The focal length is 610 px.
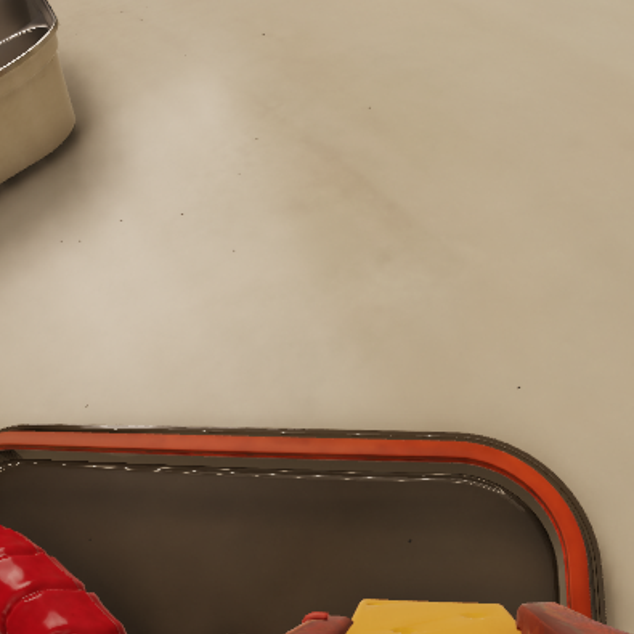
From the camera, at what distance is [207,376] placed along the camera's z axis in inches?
8.20

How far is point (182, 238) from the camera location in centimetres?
25.2

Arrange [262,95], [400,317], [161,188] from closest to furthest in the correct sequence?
1. [400,317]
2. [161,188]
3. [262,95]

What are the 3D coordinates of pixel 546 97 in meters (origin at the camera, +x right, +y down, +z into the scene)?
(0.112, -0.117, 0.288)

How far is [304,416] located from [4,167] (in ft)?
0.731

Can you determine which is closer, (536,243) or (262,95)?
(536,243)

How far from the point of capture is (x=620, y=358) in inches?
7.47

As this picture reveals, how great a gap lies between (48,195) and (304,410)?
188mm

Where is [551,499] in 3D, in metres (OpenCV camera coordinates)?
(0.061, 0.048, 0.148)

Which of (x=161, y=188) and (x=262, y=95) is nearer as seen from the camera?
(x=161, y=188)

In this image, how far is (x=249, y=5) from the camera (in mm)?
395

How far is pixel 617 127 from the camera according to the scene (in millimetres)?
268

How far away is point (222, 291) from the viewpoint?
0.231m

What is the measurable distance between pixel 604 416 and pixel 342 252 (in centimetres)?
11.3

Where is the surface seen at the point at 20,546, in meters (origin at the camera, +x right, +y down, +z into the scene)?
(-0.087, 0.060, 0.152)

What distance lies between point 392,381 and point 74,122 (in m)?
0.243

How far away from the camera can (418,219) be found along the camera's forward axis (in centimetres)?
24.0

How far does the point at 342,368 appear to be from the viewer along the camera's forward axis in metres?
0.202

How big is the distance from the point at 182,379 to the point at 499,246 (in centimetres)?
12.7

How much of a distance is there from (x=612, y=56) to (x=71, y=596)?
1.209ft

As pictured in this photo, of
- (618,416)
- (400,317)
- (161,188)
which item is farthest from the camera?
(161,188)

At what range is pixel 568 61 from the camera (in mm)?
310
